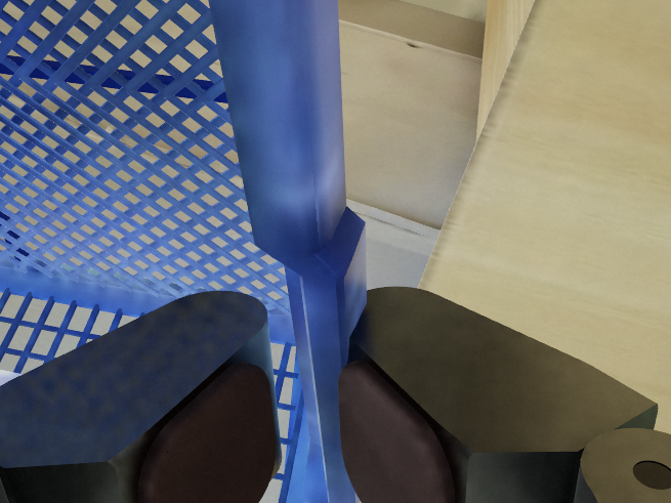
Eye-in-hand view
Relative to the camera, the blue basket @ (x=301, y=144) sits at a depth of 4 in.
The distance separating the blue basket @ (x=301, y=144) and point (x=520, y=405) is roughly 2 in.
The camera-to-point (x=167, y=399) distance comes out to 4 in.
